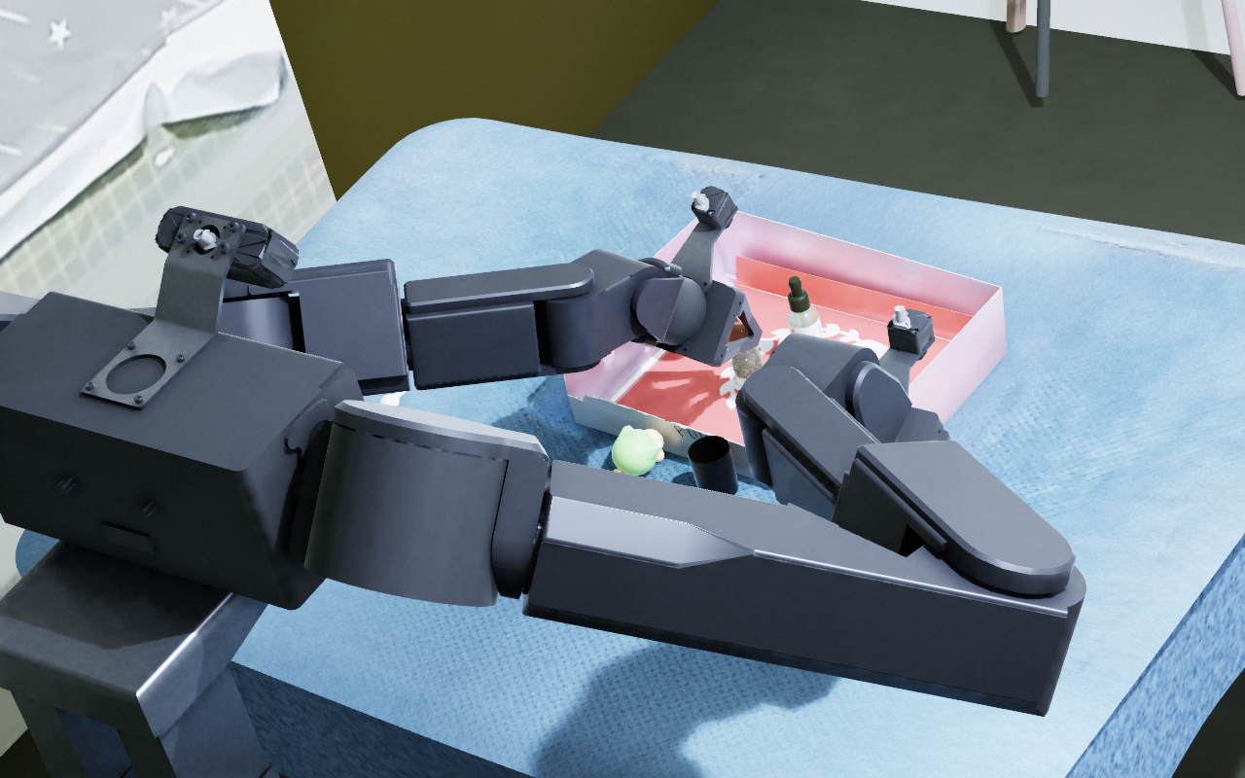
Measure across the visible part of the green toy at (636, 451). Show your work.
Actual span ≈ 4.7 cm
Edges: (612, 448), (664, 455)
Apparent span = √((664 − 612)² + (455 − 448)²) = 52 px
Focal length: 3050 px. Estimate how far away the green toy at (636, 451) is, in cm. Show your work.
Depth = focal length × actual span / apparent span = 3050 × 4.7 / 52 = 275.7 cm
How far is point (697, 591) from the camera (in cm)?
183.9
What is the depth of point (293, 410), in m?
1.872
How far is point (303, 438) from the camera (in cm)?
187.3
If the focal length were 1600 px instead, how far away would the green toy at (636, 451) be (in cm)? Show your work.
Depth = focal length × actual span / apparent span = 1600 × 4.7 / 52 = 144.6 cm
